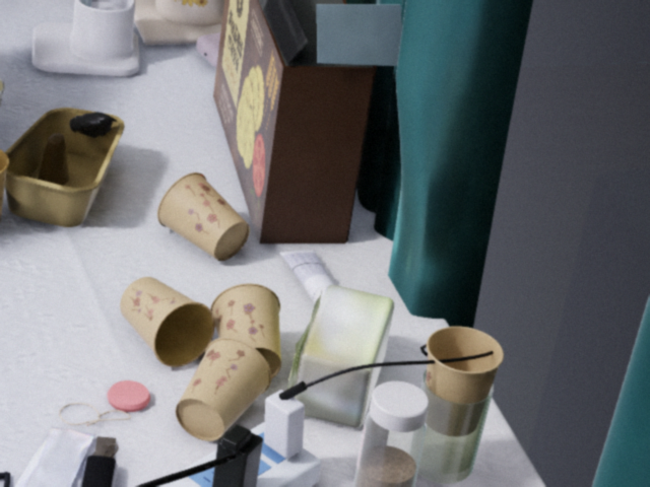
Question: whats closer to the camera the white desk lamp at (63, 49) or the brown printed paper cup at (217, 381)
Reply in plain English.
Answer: Closer: the brown printed paper cup

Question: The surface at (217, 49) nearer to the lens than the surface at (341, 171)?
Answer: Nope.

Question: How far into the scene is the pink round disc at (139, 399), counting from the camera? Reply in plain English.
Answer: That's 1.79 metres.

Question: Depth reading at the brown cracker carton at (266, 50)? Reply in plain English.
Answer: Estimated at 2.01 metres.

